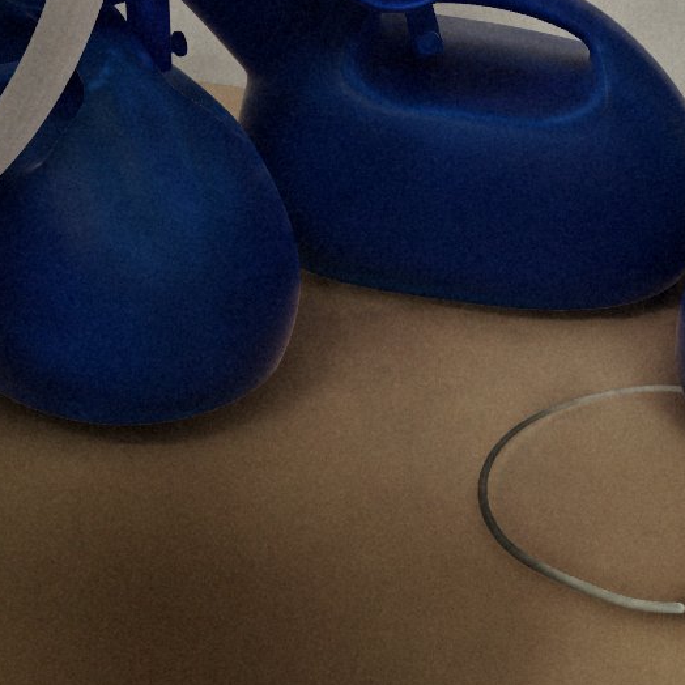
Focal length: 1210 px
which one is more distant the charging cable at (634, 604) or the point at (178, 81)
The point at (178, 81).
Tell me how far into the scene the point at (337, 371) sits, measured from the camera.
493 mm.
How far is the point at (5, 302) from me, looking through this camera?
416 mm.
